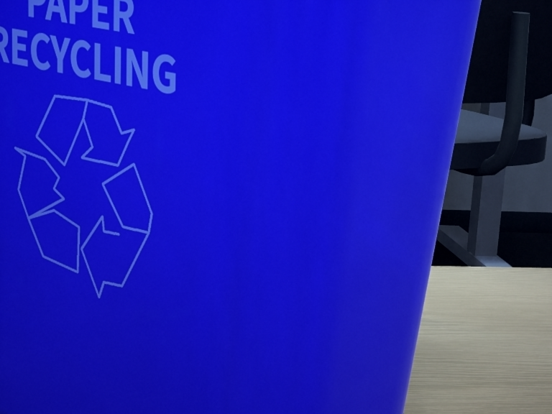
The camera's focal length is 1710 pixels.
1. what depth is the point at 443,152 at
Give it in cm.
87.2
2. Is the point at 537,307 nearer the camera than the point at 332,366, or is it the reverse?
point at 332,366
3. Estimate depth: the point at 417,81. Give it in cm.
83.3
